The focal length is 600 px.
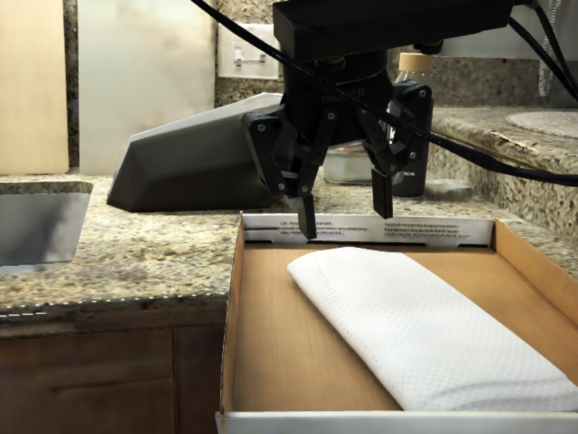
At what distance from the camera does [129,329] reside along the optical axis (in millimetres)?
588

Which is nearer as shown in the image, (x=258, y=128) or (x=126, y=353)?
(x=258, y=128)

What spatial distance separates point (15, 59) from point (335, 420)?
0.911 metres

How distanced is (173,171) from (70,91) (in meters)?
0.357

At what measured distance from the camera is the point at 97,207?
879 millimetres

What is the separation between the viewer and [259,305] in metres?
0.579

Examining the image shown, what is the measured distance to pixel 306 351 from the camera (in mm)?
498

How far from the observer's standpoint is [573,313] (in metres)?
0.566

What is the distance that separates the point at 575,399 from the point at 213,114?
0.694 m

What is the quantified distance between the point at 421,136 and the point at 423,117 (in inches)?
5.80

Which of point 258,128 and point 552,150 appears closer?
point 258,128

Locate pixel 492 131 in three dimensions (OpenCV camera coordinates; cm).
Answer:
(33.2, -13.9, 97.2)

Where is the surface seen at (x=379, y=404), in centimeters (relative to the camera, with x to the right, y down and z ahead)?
(6.5, 13.5, 43.0)

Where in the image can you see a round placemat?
[548, 125]

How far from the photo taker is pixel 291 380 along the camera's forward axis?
45.6 centimetres

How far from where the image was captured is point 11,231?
1.020m

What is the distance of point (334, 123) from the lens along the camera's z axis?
0.422m
